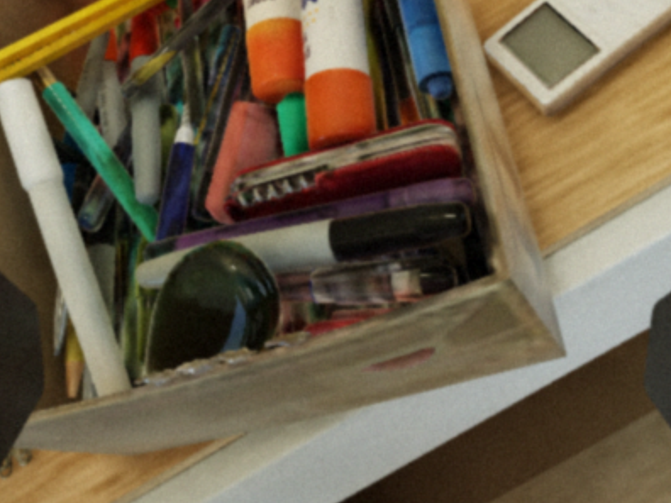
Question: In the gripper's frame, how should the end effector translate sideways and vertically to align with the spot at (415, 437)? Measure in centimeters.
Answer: 4.9 to the right, 20.7 down

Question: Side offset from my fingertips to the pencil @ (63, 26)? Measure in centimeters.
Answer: 11.6 to the left

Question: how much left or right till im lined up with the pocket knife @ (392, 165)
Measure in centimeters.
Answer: 2.4 to the right

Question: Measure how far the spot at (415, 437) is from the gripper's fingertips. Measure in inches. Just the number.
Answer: 13.6

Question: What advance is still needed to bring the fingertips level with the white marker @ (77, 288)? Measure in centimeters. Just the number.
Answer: 19.9

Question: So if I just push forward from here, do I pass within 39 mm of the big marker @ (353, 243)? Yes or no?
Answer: No.

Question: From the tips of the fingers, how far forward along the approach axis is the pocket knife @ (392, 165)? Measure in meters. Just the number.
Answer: 0.188

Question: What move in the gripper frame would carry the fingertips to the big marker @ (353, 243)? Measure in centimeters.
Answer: 1.0 to the right, 5.7 down, 16.9 forward

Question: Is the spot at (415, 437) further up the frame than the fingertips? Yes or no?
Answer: No.

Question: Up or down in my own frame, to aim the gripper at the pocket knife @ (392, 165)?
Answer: down

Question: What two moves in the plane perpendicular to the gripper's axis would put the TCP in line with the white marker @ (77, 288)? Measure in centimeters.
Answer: 9.5 to the left, 8.9 down

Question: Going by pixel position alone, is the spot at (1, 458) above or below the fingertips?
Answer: Below.

